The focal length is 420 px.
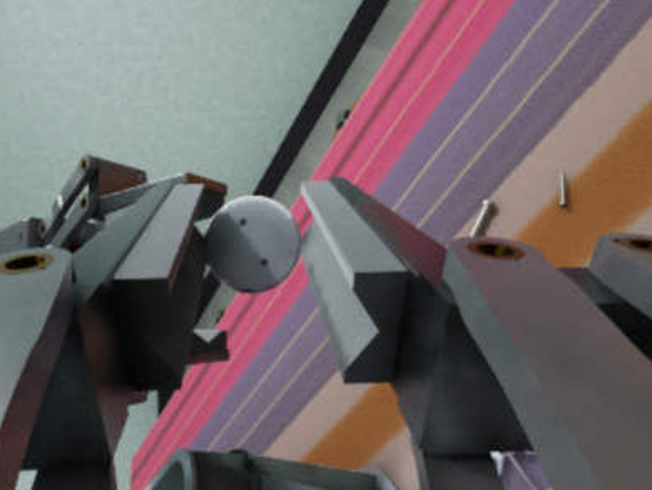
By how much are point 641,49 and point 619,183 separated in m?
0.089

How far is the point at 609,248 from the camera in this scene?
0.056 metres

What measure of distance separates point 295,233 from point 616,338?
8.8 centimetres

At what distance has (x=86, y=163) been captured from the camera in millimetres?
188

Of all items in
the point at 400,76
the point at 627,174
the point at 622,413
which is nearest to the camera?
the point at 622,413

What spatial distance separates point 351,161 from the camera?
0.532 metres

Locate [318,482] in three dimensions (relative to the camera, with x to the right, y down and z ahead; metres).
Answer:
(-0.006, 0.169, 0.284)

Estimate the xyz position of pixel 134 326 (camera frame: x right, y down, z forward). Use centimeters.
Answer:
(-2.8, 1.2, 5.6)

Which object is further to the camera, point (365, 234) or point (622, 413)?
point (365, 234)

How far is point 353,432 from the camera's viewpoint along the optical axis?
1.187 feet

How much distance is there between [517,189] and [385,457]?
0.224 metres

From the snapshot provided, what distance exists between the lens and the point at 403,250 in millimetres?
66

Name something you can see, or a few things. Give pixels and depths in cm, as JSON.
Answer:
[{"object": "round grey cap", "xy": [266, 255], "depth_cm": 11.4}]

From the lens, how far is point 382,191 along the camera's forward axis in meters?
0.462

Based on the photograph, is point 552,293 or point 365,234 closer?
point 552,293

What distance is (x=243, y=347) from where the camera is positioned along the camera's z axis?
0.581m

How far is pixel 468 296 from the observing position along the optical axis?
4.4 cm
